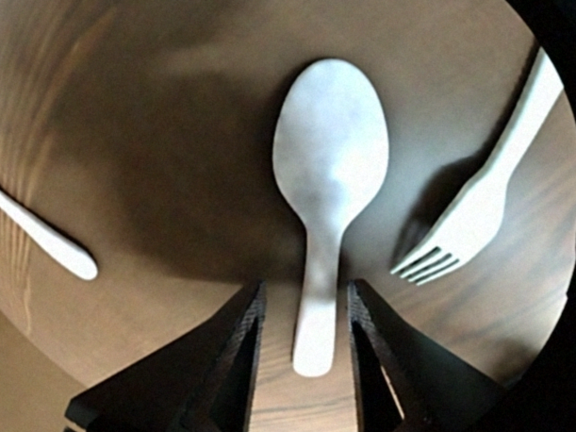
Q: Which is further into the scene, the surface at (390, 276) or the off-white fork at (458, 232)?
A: The surface at (390, 276)
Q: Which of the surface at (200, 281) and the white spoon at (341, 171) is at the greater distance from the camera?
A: The surface at (200, 281)
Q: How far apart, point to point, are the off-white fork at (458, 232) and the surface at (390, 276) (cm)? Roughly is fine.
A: Roughly 4 cm
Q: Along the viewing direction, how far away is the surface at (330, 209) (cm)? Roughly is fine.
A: Roughly 8 cm
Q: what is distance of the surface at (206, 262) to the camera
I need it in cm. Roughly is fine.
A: Roughly 11 cm
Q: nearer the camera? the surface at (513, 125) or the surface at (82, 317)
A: The surface at (513, 125)
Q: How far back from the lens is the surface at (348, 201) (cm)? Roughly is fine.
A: Roughly 8 cm
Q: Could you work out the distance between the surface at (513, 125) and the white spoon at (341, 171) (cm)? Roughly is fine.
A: Roughly 6 cm
